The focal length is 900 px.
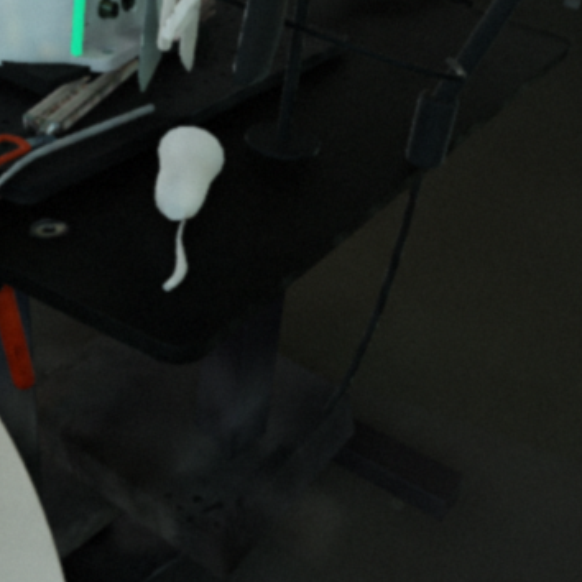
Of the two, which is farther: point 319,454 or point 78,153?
point 319,454

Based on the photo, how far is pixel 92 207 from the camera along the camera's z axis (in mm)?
629

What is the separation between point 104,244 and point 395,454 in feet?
3.255

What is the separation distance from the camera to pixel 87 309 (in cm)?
54.4

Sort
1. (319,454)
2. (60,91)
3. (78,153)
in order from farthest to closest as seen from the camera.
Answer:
1. (319,454)
2. (60,91)
3. (78,153)

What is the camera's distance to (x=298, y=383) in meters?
1.459

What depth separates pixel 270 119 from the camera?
77.7 centimetres

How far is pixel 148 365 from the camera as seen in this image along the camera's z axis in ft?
4.762

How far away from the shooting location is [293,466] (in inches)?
52.84

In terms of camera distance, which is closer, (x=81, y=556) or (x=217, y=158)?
(x=217, y=158)

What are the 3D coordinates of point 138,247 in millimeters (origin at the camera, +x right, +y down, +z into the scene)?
(-100, -29, 598)

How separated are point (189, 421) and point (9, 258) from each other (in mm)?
821

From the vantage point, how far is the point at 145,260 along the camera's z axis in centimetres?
58.7

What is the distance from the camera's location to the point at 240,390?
122.8 cm

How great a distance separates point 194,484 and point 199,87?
0.673 meters

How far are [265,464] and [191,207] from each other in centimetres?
76.9

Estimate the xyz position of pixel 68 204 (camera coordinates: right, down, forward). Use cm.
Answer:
(-15.4, -6.0, 62.9)

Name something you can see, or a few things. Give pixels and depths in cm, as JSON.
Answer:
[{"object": "white pear-shaped gadget", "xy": [194, 171], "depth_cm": 61.5}]
